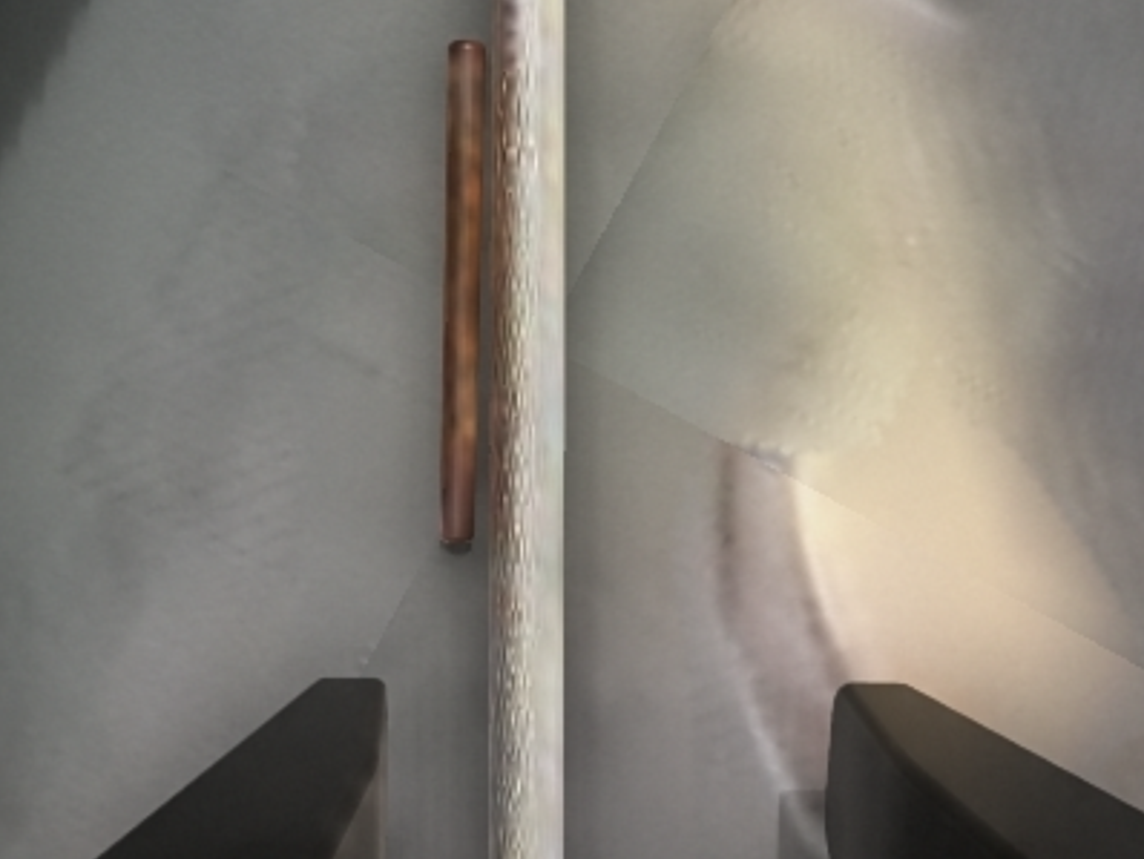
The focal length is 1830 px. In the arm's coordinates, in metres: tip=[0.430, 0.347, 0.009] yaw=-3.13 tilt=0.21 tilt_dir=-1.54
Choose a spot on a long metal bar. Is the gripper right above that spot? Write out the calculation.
Long metal bar: at (527, 79)
Going straight down, the gripper lands at: (588, 698)
Gap right in the image ≈ -0.005 m
Gap up in the image ≈ 0.041 m
Image right, in the arm's axes = (cos(yaw), sin(yaw)) = (cos(-3.13), sin(-3.13)) = (-1.000, -0.012)
Image up, in the arm's axes = (-sin(yaw), cos(yaw)) = (0.012, -1.000)
Move = gap right × image right + gap up × image up = -0.005 × (-1.000, -0.012) + 0.041 × (0.012, -1.000) = (0.005, -0.041) m
Goal = tip + move = (0.430, 0.347) + (0.005, -0.041) = (0.435, 0.306) m
Distance to move = √(0.005² + (-0.041)²) = 0.041 m
Lined up (within 0.02 m)? 0.041 ≥ 0.02, so no
